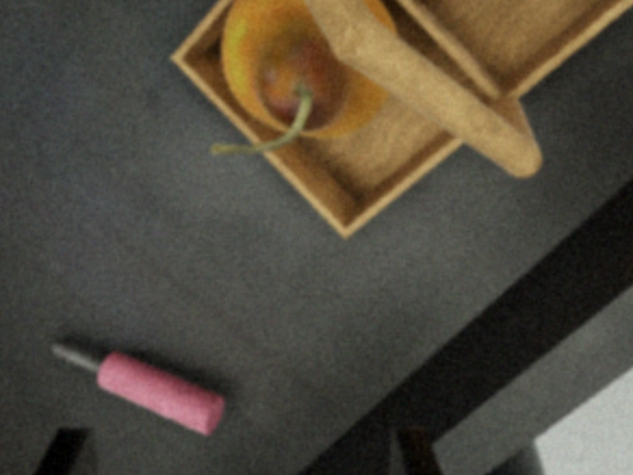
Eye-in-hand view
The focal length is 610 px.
Input: What's the distance to pixel (233, 395) from the camera position?
Output: 38.8 centimetres
Input: What's the distance to pixel (16, 176) from the camera position?
Output: 35.9 centimetres
Input: What's the distance to pixel (395, 122) from the camera position?
Output: 29.2 centimetres
Input: What's the distance to pixel (345, 146) from the camera position?
Output: 30.3 centimetres
